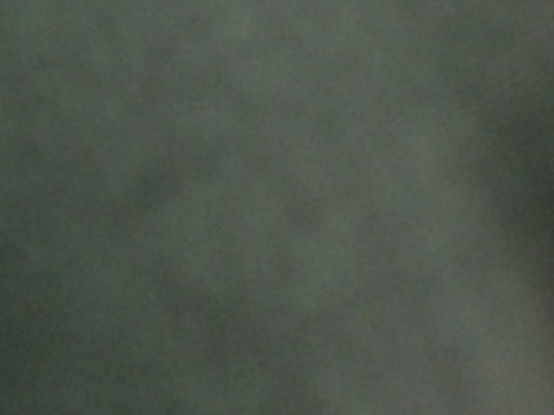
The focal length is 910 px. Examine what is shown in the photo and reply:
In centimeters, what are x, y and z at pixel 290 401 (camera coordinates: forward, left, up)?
(25.2, -0.4, -5.3)

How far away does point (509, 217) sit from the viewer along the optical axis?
26.1 centimetres

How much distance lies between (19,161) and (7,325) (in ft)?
0.150

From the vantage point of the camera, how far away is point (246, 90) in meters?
0.260

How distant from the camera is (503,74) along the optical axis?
0.265 meters

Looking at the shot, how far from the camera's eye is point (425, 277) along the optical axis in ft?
0.847

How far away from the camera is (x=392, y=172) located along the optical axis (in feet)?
0.854

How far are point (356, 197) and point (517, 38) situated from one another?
66mm

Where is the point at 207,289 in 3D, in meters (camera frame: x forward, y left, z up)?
(0.253, 0.019, -0.023)

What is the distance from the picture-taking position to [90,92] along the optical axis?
0.841 ft

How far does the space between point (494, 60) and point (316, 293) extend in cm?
8.4

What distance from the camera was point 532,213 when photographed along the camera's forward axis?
262 mm

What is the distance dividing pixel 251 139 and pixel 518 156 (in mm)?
76

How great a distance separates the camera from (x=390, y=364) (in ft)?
0.837

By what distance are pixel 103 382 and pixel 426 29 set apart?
13.5cm

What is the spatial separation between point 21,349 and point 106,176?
2.10 inches

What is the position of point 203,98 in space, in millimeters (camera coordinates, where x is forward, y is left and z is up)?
(258, 21, 31)

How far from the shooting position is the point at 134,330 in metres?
0.251
